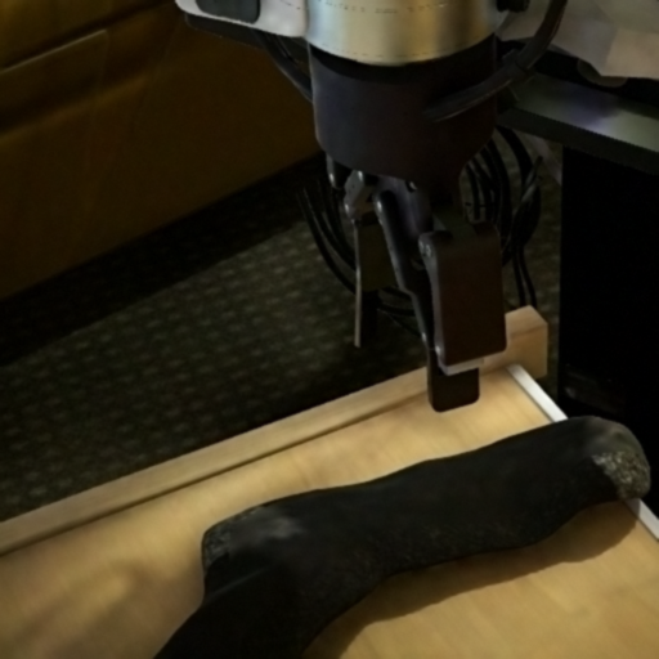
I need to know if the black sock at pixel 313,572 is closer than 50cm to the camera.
no
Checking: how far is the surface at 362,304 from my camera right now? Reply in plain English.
Its depth is about 130.0cm.
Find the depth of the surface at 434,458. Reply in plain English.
Somewhere near 97.3cm.
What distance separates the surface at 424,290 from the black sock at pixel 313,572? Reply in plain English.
The distance is about 15.6cm.
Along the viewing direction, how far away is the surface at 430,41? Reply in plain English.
About 73.5cm from the camera.
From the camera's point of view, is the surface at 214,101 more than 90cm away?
yes
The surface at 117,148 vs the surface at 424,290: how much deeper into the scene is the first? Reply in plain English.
My estimate is 125.5cm.
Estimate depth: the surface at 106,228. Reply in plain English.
Around 210.8cm.
